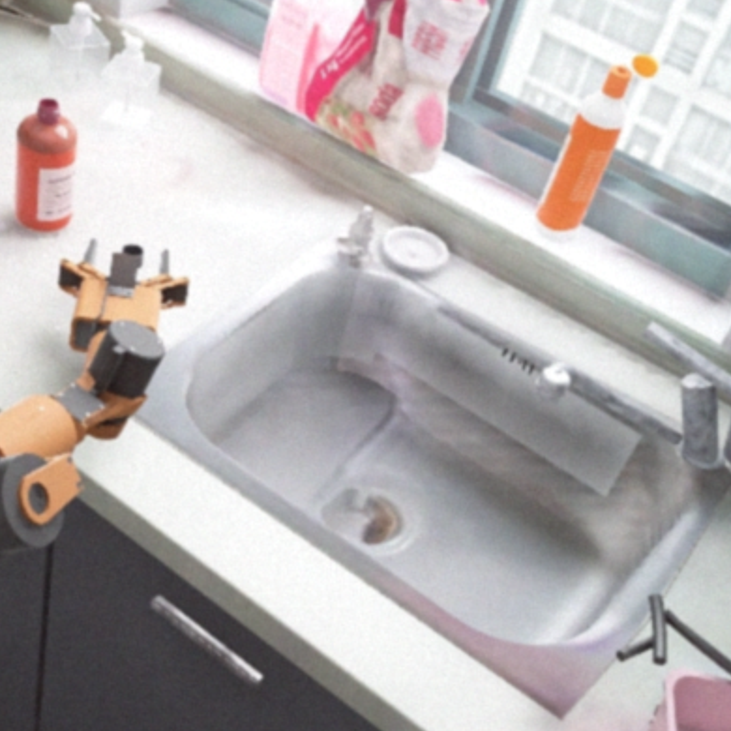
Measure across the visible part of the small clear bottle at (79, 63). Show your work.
Real size ≈ 7.5 cm
Edges: (79, 36), (79, 93)
Size in pixels = 93 − 36 = 57 px
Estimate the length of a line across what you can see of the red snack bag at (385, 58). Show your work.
Real size ≈ 14.7 cm
Edges: (339, 43), (451, 81)
Size in pixels = √((451 − 339)² + (81 − 43)²) = 118 px
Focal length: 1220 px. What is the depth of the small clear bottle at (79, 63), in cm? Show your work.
Depth = focal length × real size / size in pixels = 1220 × 7.5 / 57 = 160.5 cm
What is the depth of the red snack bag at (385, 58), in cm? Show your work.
Depth = focal length × real size / size in pixels = 1220 × 14.7 / 118 = 152.0 cm
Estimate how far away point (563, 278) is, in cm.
144.6
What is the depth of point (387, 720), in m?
1.047
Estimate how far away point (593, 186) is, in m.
1.435
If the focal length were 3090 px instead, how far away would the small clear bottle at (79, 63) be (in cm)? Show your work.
Depth = focal length × real size / size in pixels = 3090 × 7.5 / 57 = 406.6 cm
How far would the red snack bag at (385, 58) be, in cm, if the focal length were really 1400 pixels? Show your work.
Depth = focal length × real size / size in pixels = 1400 × 14.7 / 118 = 174.4 cm
